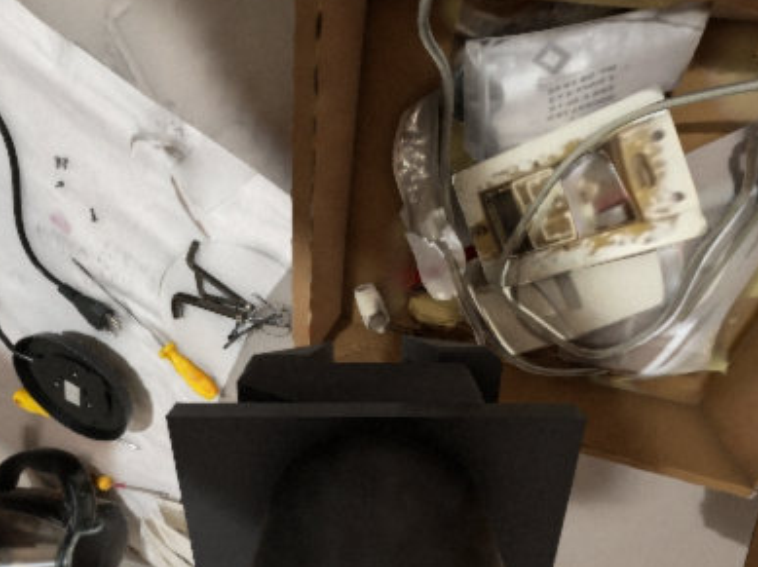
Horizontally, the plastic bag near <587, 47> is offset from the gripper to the right.
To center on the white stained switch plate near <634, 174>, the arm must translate right.
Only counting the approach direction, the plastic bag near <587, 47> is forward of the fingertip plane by 13mm.
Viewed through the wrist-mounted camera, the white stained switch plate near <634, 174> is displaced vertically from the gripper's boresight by 86mm up.
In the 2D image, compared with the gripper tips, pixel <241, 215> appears higher.
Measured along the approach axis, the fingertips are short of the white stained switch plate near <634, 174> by 10mm.
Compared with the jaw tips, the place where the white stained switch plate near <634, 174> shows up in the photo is higher.
